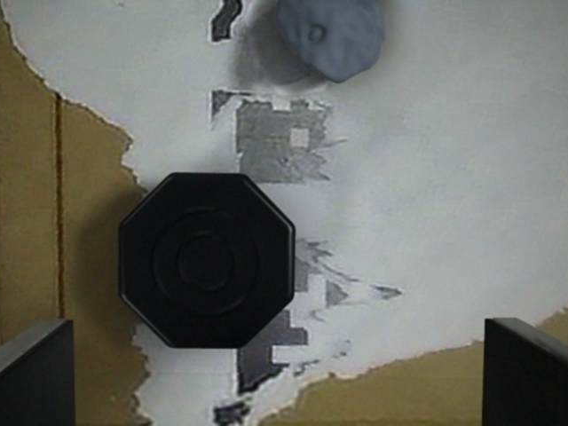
> Distance the end effector must still advance to draw even with the black octagonal container near (184, 249)?
The black octagonal container near (184, 249): 42 millimeters.
> Would a move to the left bring the gripper in line with the black octagonal container near (184, 249)? Answer yes or no.
Yes
> whats the distance to the spot at pixel (449, 294) from the gripper fingers
About 95 millimeters straight-line.
> Is the spot at pixel (199, 371) positioned less than 100 millimeters from the arm's fingertips? Answer yes or no.
Yes
> Does the end effector have to travel left to line up with the spot at pixel (492, 119)? Answer yes or no.
No
> How deep is the spot at pixel (492, 119) relative to the fingertips, in the gripper's pointing direction?
I'd say 73 millimeters.
> Estimate the vertical offset, in the gripper frame, from the end-effector axis to the black octagonal container near (184, 249).
17 millimeters up in the wrist view.
